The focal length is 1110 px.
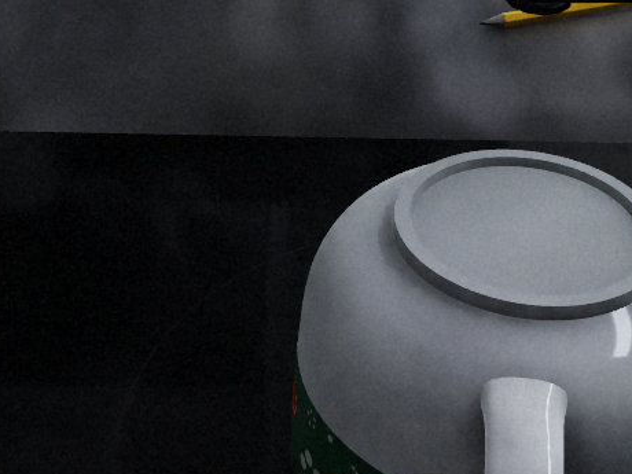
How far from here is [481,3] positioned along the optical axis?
63.0 cm

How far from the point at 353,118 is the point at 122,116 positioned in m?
0.107

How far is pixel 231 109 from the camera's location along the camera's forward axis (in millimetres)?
523

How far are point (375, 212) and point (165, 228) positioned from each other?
6.05 inches

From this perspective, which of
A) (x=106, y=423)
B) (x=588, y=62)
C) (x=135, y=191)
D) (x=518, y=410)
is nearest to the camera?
(x=518, y=410)

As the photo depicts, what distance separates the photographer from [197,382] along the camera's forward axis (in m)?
0.365

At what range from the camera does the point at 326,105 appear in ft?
1.737

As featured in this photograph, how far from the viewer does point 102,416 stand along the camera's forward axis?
0.352 meters

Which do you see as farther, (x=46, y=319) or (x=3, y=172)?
(x=3, y=172)

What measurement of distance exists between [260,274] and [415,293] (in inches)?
5.85

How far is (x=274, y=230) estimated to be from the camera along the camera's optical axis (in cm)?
43.6

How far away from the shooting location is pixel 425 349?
0.263 metres

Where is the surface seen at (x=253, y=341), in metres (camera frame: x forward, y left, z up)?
(0.383, 0.021, -0.036)

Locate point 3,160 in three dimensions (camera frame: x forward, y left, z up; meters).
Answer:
(0.470, 0.132, 0.033)

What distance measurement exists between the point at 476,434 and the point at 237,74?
32.8 cm

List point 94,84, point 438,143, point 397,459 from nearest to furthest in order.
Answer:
point 397,459
point 438,143
point 94,84

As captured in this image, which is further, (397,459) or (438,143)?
(438,143)

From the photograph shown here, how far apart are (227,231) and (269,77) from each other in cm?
14.0

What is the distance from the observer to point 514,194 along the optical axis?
30.2cm

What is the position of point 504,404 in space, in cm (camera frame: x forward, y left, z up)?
(25.0, -4.3, -3.8)

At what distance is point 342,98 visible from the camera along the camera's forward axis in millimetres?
535

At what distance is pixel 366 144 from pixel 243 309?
12.4cm
